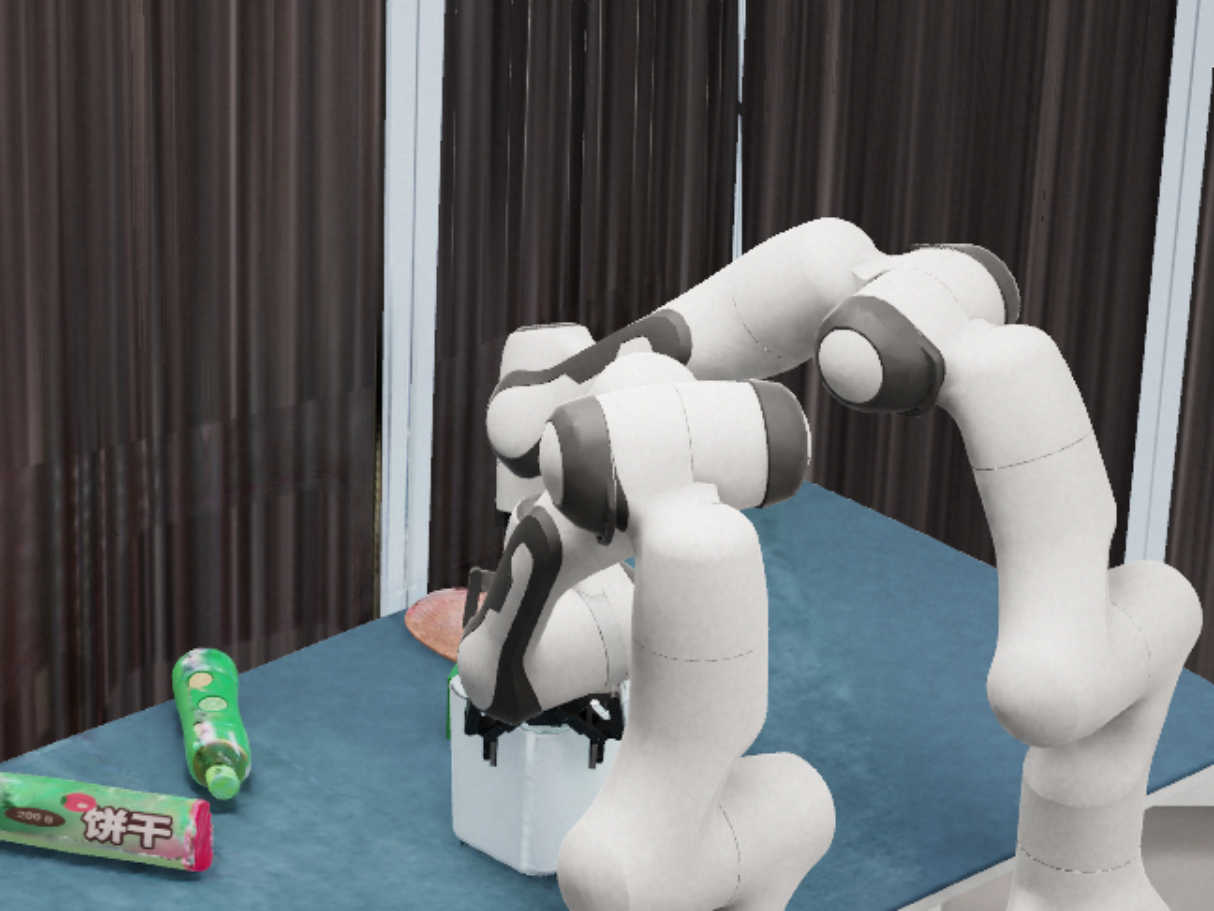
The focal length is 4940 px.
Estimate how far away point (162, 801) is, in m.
4.64
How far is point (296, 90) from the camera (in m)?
4.88
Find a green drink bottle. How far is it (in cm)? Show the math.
Position in the image: (199, 672)
Edge pixels: (181, 721), (239, 712)
Apparent span = sqrt((239 - 181)**2 + (721 - 712)**2) = 59 px
Physical span ~ 5.7 cm
Depth = focal length * physical span / apparent span = 4940 * 5.7 / 59 = 477.3 cm
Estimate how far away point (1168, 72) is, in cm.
557.2
